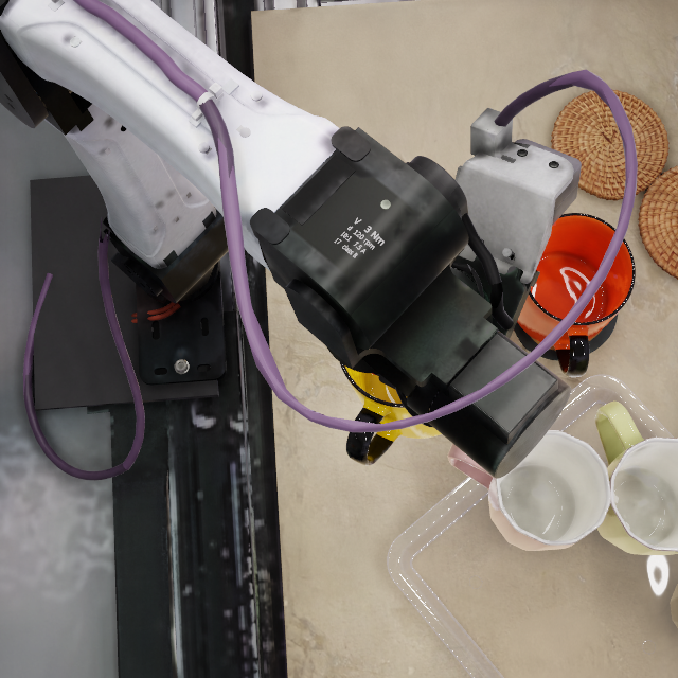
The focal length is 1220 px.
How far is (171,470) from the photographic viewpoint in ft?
3.243

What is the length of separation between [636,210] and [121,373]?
457 millimetres

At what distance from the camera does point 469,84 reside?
1.073 metres

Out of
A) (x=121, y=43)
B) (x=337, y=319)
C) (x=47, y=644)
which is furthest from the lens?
(x=47, y=644)

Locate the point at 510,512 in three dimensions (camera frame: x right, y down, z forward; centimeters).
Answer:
(13.6, 13.8, 97.0)

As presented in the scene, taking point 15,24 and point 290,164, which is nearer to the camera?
point 290,164

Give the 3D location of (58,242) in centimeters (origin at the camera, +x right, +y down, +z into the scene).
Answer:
(-23.7, -8.2, 102.8)

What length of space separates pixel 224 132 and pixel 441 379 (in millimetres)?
146

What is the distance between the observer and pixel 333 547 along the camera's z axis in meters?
0.976

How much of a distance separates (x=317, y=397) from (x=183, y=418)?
0.364 ft

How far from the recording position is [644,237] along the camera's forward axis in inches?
40.57

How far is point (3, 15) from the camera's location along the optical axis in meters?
0.575

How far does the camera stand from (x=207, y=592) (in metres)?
0.965

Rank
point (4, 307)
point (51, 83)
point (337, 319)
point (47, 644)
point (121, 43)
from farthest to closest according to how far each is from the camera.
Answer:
1. point (4, 307)
2. point (47, 644)
3. point (51, 83)
4. point (121, 43)
5. point (337, 319)

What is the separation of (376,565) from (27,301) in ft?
1.194

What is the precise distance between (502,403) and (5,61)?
29.9 cm

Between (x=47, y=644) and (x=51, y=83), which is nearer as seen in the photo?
(x=51, y=83)

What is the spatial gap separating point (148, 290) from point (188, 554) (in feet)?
0.710

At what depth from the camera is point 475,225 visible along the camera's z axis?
2.222 ft

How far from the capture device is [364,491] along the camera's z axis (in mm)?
987

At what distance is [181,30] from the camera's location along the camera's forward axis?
0.563m

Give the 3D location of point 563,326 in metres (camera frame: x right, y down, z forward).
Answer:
(0.095, -0.005, 0.515)

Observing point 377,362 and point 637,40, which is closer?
point 377,362
